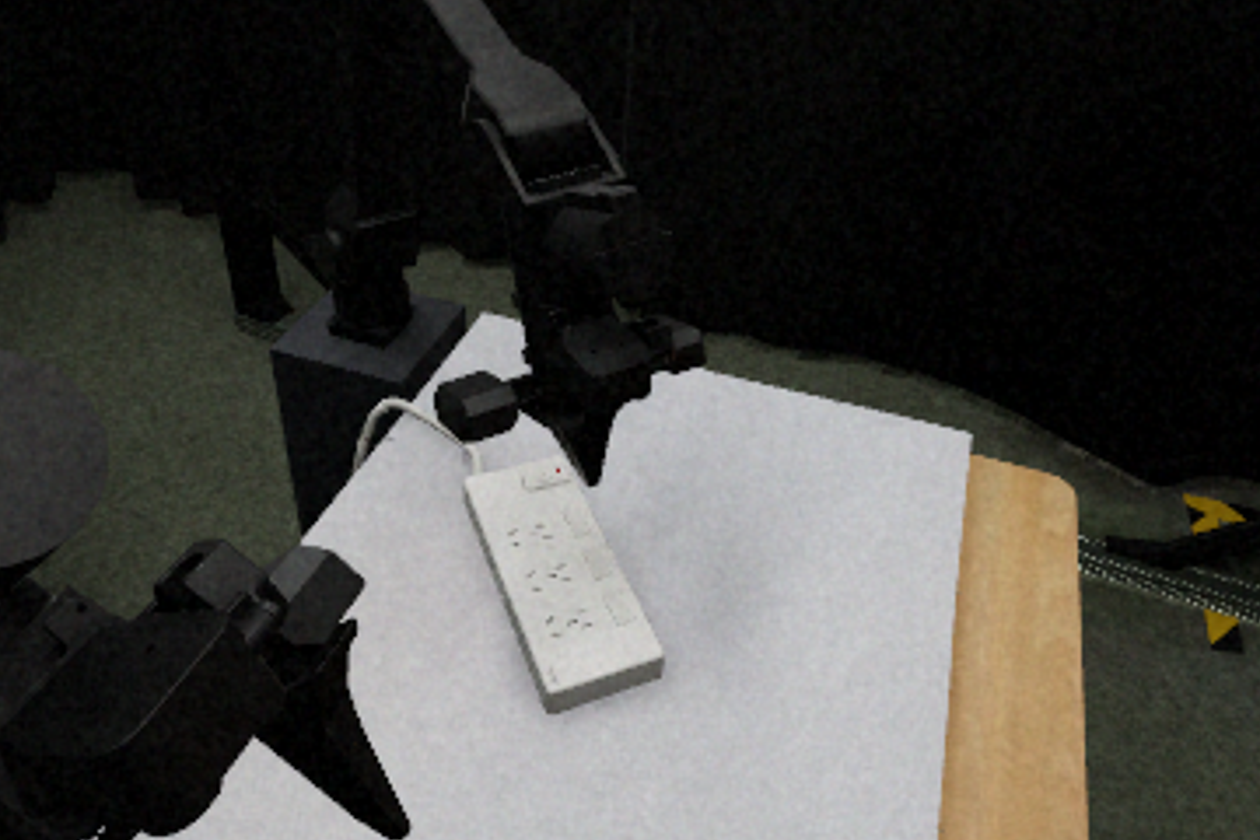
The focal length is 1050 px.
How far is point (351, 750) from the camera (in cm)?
36.6
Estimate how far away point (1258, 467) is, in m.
1.926
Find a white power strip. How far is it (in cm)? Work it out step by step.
Location: (565, 554)
Edge pixels: (501, 600), (615, 555)
Apparent size = sqrt((615 - 501)^2 + (600 - 555)^2) = 123 px
True size ≈ 9.3 cm
Depth = focal length * true size / apparent size = 1050 * 9.3 / 123 = 79.4 cm
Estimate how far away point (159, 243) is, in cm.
232.0
